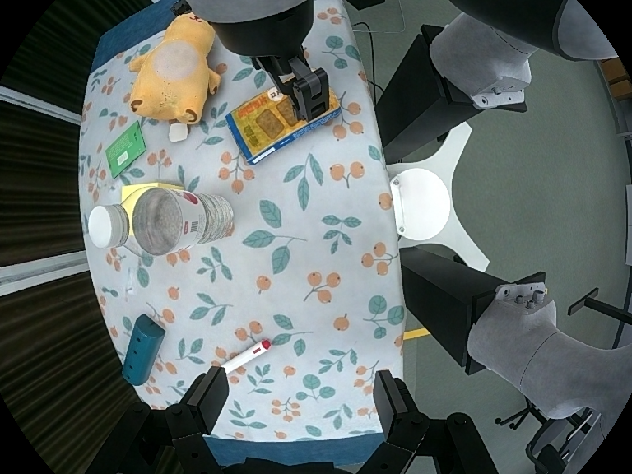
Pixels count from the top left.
depth reading for the spot at pixel column 388, row 229 (centimeters): 33.9
the clear water bottle at column 183, row 216 observed depth (centimeters): 19.2
3D dist the green packet at column 124, row 147 to the spot at pixel column 325, row 88 (centimeters): 38.4
the green packet at column 124, row 147 distance from lens (centimeters): 32.0
depth to the spot at pixel column 325, row 88 (centimeters): 16.7
